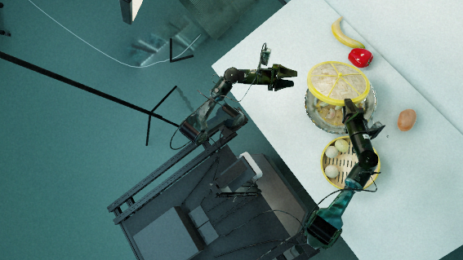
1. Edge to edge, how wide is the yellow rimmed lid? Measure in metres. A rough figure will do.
0.2 metres.
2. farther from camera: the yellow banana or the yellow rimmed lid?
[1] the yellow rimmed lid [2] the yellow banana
2
